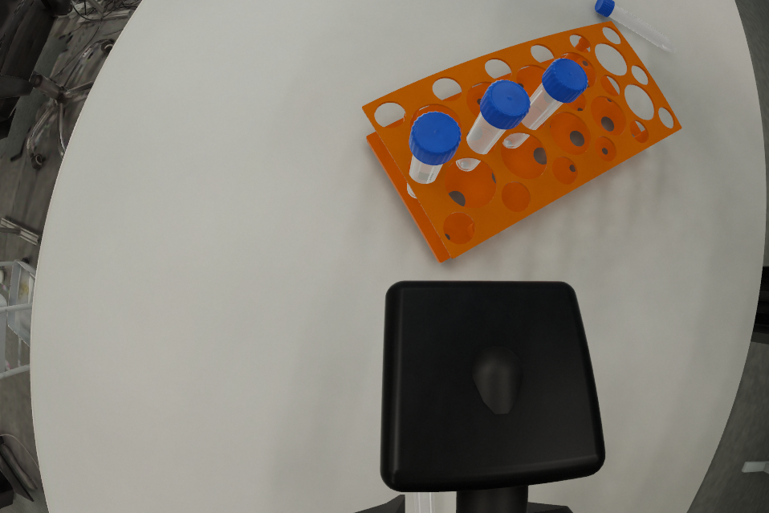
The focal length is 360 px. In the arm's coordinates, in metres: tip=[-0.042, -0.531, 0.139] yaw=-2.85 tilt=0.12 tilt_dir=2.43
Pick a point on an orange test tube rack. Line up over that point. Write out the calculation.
Orange test tube rack: pixel (485, 202)
Where the gripper would land: (428, 454)
Error right in the picture ≈ 0.040 m
Error up in the picture ≈ 0.173 m
Picture right, in the arm's axes = (cos(yaw), sin(yaw)) = (cos(-2.85), sin(-2.85)) = (-0.958, -0.287)
Picture up, in the arm's axes = (-sin(yaw), cos(yaw)) = (0.287, -0.958)
Move = error right × picture right + error up × picture up = 0.040 × (-0.958, -0.287) + 0.173 × (0.287, -0.958) = (0.011, -0.177) m
Target = tip + move = (-0.042, -0.531) + (0.011, -0.177) = (-0.031, -0.708) m
Length of the move = √(0.011² + (-0.177)²) = 0.177 m
Lined up before moving (within 0.02 m)? 0.177 ≥ 0.02, so no
